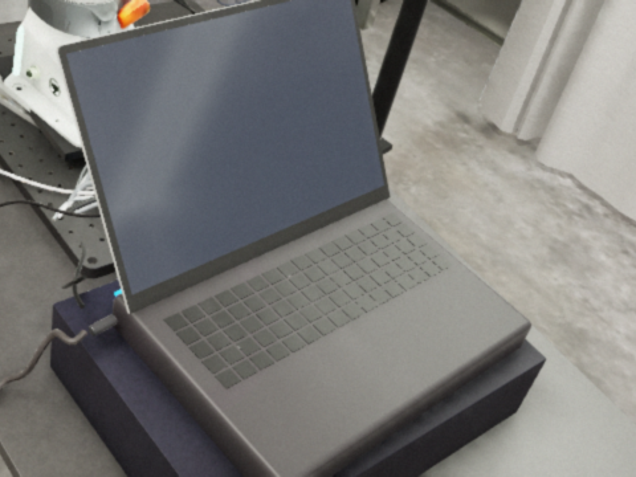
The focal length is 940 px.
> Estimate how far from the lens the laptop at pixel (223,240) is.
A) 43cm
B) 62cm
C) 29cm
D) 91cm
D) 91cm
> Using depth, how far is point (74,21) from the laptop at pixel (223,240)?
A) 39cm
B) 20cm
A) 39cm
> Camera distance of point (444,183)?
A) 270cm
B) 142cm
A) 270cm
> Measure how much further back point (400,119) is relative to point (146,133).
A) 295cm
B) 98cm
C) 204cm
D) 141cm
C) 204cm
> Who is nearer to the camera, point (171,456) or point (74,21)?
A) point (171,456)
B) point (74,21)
A) point (171,456)
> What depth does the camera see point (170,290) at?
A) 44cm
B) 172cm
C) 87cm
C) 87cm
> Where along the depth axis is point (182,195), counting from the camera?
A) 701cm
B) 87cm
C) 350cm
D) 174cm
B) 87cm
